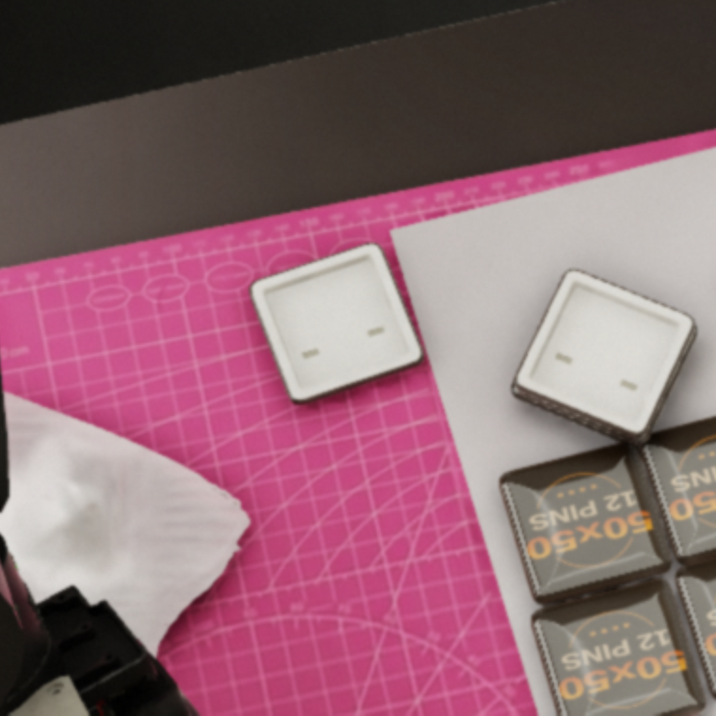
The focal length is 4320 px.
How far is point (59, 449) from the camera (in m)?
1.501
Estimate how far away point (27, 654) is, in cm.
134.8
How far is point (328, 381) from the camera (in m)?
1.522
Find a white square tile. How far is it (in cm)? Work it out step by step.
Pixel: (313, 323)
Edges: (269, 345), (402, 301)
Size in pixels = √((402 − 269)² + (345 − 301)²) = 140 px
Physical size ≈ 5.0 cm
Distance from the camera = focal length × physical size / size in pixels = 4320 × 5.0 / 140 = 154.3 cm
